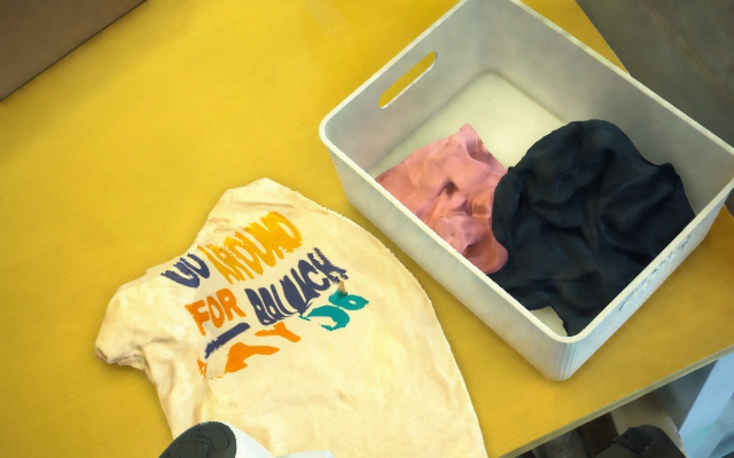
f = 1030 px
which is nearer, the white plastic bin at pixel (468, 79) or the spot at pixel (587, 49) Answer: spot at pixel (587, 49)
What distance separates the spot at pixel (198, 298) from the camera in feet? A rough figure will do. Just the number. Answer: 4
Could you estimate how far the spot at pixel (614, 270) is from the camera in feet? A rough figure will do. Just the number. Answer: 4
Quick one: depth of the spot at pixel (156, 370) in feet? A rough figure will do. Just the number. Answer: 4
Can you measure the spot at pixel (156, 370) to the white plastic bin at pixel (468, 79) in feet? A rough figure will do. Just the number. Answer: 2
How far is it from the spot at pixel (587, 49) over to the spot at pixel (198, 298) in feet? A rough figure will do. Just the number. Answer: 2
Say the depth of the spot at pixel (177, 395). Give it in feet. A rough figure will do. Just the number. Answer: 4
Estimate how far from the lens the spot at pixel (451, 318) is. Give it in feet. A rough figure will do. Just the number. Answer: 4
